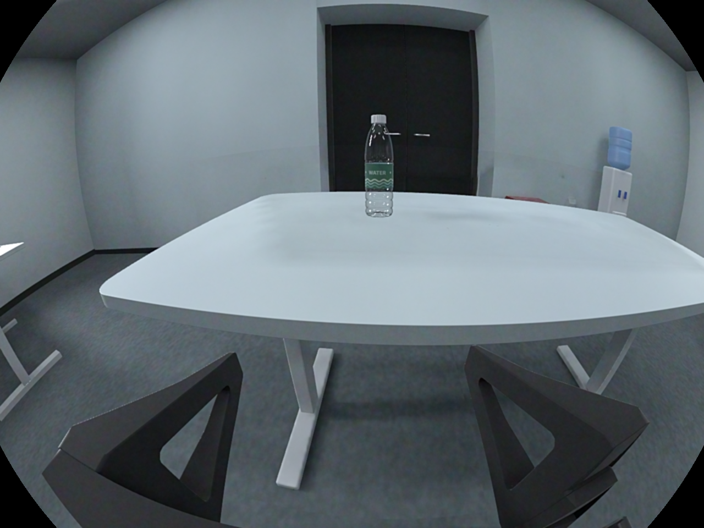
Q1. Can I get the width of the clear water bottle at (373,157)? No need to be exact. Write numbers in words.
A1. six centimetres

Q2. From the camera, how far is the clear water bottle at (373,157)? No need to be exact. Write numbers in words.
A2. fifty-four centimetres

